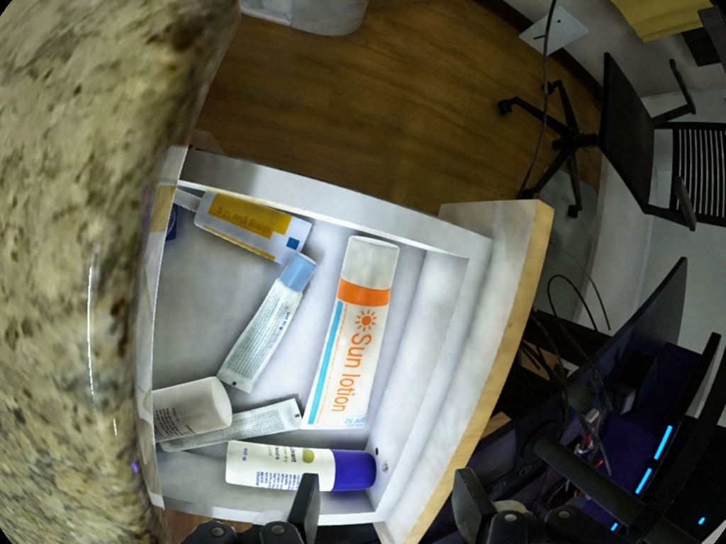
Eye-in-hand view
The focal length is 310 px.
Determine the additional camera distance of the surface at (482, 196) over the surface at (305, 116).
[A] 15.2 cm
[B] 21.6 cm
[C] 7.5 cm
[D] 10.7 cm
[B]
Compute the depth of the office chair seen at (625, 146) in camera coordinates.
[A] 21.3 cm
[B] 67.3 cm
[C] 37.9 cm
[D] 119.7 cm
[B]
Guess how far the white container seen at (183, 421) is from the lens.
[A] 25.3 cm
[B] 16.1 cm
[B]
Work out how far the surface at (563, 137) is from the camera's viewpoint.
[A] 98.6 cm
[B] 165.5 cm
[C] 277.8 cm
[A]
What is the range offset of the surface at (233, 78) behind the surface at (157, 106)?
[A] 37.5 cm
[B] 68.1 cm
[B]
